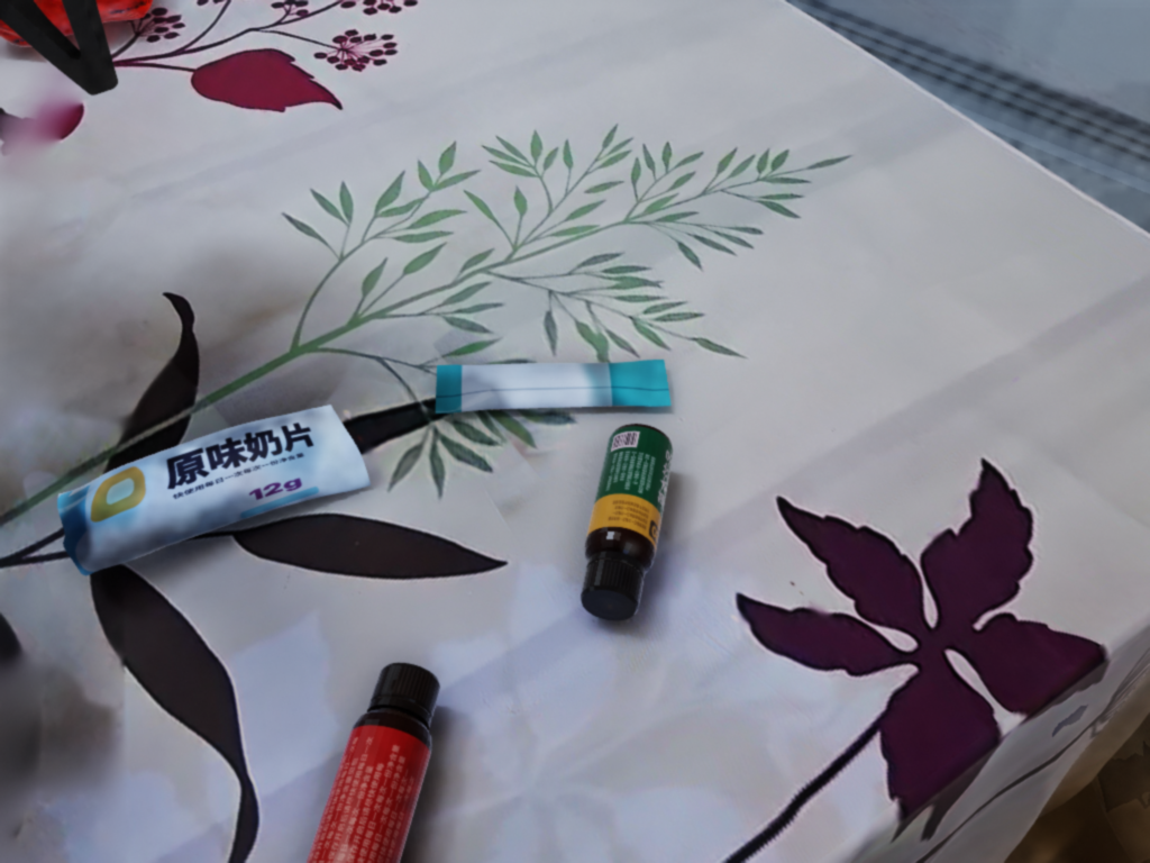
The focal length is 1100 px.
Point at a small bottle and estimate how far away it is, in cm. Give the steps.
Location: (380, 773)
Opposite edges: (334, 780), (415, 807)
Apparent span = sqrt((415 - 334)**2 + (807 - 780)**2) = 85 px
Actual span ~ 2.5 cm
Depth = focal length * actual span / apparent span = 1100 * 2.5 / 85 = 32.4 cm
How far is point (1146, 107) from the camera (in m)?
0.759
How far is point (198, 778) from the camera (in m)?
0.339
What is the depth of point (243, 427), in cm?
39.2
